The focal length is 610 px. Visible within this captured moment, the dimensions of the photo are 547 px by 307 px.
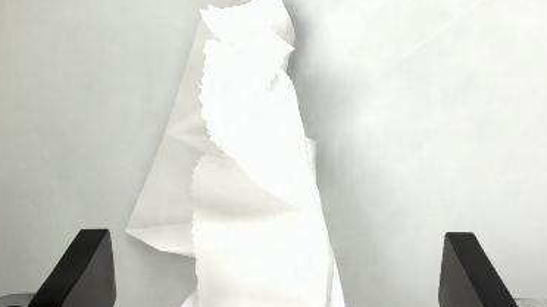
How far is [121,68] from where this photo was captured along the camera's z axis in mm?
303

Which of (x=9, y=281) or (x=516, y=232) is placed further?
(x=9, y=281)

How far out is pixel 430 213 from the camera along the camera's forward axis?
228 mm

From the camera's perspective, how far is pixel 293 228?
18.2 cm

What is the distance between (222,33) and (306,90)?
0.054 m

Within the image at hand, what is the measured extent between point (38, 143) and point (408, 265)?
236mm

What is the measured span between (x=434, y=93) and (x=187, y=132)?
0.389 ft

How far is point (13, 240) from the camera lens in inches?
16.68

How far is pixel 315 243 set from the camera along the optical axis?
7.08 inches

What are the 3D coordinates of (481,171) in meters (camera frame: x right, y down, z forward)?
(0.072, 0.006, 0.211)

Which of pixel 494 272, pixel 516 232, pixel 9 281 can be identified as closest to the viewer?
pixel 494 272

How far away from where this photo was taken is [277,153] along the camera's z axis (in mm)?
182

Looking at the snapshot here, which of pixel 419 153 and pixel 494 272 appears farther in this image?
pixel 419 153

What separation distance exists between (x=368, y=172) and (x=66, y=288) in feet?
0.450

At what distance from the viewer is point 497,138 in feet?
0.670

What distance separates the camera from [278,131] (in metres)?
0.184

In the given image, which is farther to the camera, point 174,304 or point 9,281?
point 9,281

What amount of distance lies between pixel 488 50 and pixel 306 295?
0.098 metres

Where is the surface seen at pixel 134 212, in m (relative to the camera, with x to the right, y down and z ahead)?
(-0.074, 0.032, 0.328)

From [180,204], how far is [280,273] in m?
0.133

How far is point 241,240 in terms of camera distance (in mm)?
192

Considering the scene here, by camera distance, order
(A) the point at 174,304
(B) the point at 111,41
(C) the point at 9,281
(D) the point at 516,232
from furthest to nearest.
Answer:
(C) the point at 9,281 → (A) the point at 174,304 → (B) the point at 111,41 → (D) the point at 516,232

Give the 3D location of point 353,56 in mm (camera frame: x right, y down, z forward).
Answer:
(30, -36, 226)
